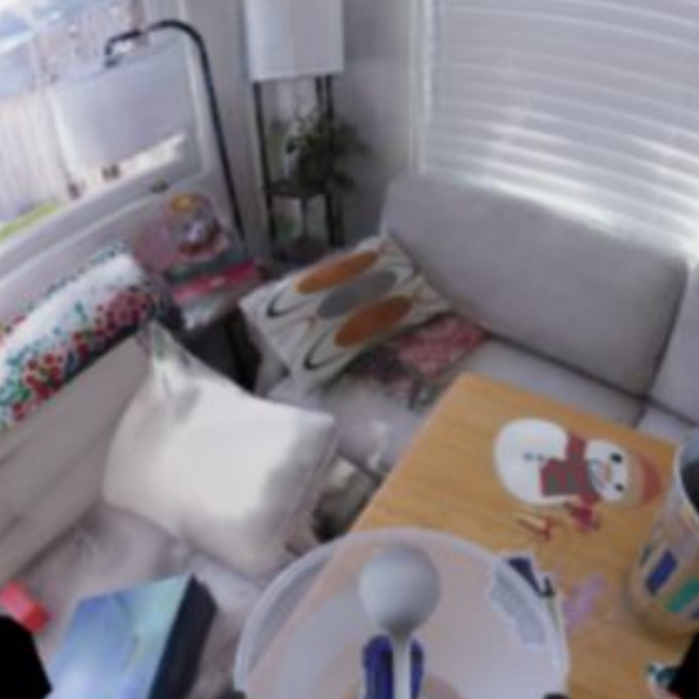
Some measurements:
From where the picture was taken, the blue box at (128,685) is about 66 centimeters away.
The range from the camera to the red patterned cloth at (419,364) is 126 centimeters.
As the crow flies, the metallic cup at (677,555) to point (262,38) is 170 centimeters.
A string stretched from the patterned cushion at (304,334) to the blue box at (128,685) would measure 83 centimeters.
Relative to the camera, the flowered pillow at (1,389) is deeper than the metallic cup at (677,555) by 75 centimeters.
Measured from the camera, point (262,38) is 144 centimeters away.
